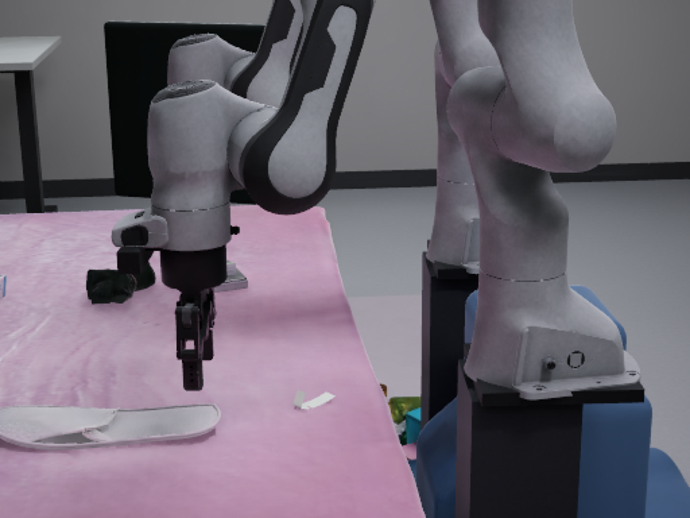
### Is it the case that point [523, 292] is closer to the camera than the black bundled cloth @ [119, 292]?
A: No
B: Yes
B

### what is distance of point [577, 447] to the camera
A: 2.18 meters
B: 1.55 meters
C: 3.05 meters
B

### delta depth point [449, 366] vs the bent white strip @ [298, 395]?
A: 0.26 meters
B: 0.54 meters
B

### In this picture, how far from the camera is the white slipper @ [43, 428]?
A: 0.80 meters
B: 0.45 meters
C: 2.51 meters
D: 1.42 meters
D

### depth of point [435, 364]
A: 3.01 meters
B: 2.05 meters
B

